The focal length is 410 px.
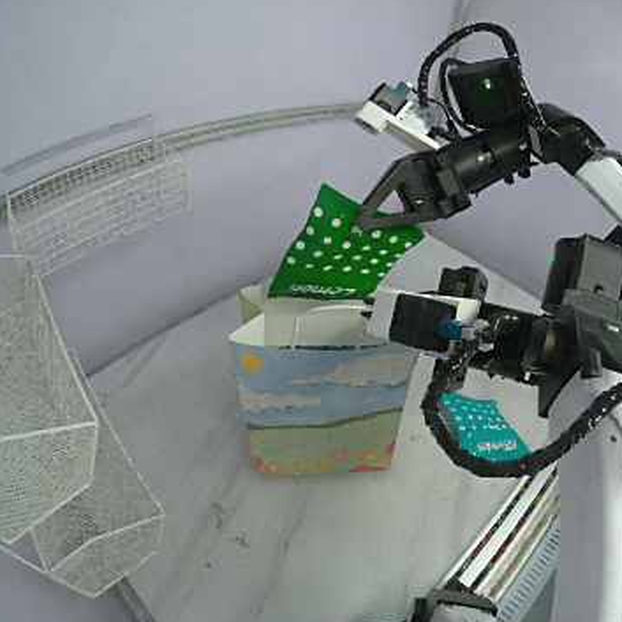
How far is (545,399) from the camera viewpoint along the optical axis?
210 millimetres

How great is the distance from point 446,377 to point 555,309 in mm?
149

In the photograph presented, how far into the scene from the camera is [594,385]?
0.540ft

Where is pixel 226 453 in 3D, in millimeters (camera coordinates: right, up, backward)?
(-143, -222, -626)

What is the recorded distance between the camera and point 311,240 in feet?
1.41

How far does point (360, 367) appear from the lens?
1.453 ft

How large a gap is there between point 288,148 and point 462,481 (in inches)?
29.02

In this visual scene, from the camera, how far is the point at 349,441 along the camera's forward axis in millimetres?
540

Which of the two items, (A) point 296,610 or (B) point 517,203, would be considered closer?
(A) point 296,610

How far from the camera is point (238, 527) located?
53.0cm

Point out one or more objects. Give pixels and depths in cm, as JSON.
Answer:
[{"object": "green snack bag", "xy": [311, 273], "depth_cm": 44.9}]

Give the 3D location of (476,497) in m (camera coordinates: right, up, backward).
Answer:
(0.254, -0.291, -0.555)

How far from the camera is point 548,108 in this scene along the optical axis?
14.46 inches

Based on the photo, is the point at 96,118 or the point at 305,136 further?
the point at 305,136

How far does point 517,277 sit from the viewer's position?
108.5cm

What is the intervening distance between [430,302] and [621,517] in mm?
154

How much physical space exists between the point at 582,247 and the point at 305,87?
0.71 meters
